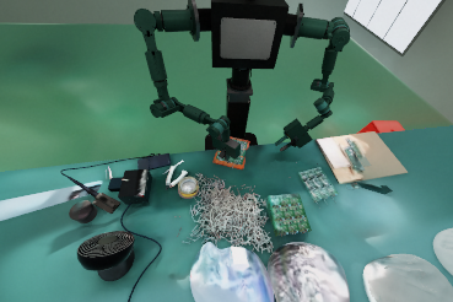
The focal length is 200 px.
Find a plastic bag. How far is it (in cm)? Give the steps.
Location: (216, 281)
Endpoints: (190, 286), (272, 286)
Apparent size = 272 − 190 = 82 px
Real size ≈ 32.2 cm
Distance = focal length × real size / apparent size = 200 × 32.2 / 82 = 78.5 cm
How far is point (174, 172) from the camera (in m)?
1.09
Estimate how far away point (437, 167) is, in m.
1.27
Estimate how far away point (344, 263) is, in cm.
88.2
